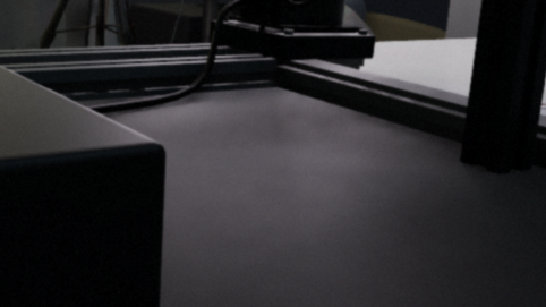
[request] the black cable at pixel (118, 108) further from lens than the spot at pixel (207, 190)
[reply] yes
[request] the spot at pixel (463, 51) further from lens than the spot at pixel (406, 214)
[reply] yes
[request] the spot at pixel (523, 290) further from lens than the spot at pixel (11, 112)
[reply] yes
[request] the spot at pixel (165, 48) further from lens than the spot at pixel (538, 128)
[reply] yes
